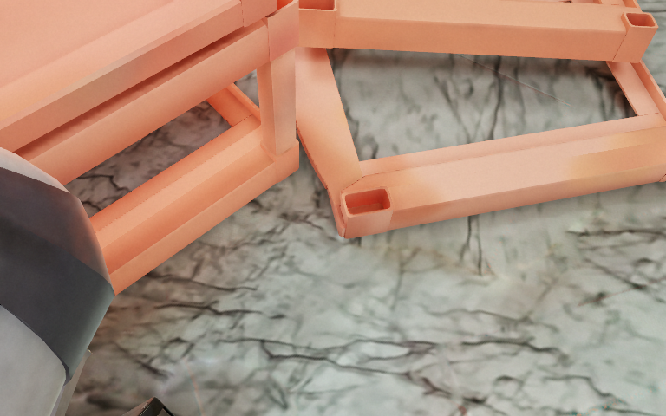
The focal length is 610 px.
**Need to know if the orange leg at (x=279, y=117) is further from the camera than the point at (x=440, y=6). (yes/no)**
No.

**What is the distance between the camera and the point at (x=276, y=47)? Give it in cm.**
41.7

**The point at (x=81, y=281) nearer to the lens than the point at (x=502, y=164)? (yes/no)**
Yes.

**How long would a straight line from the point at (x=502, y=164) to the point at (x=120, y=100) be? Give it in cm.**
33.1

